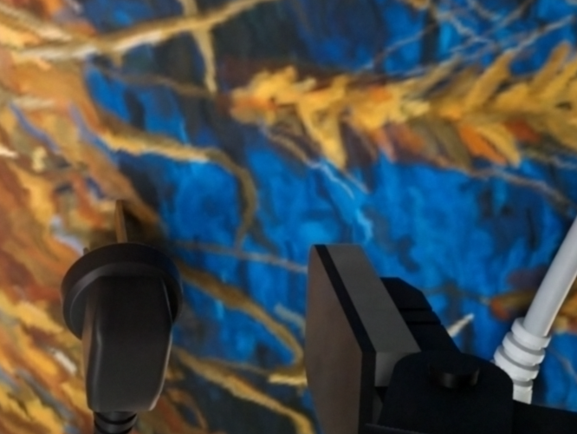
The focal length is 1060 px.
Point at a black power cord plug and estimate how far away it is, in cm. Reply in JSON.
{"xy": [120, 318], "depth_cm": 26.1}
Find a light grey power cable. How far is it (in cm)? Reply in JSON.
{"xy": [547, 300], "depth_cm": 29.5}
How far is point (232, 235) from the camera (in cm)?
30.1
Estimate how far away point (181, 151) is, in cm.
29.1
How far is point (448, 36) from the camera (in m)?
0.279
